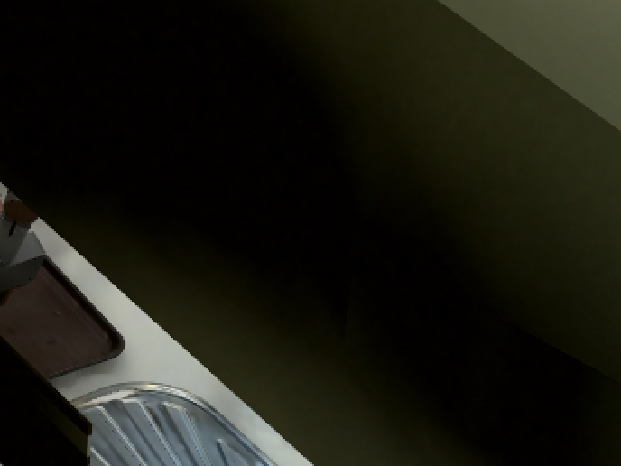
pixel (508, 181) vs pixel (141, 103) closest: Pixel (508, 181)
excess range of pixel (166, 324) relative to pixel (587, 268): 0.7 m
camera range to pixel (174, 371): 4.4 m
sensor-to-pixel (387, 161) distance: 2.8 m
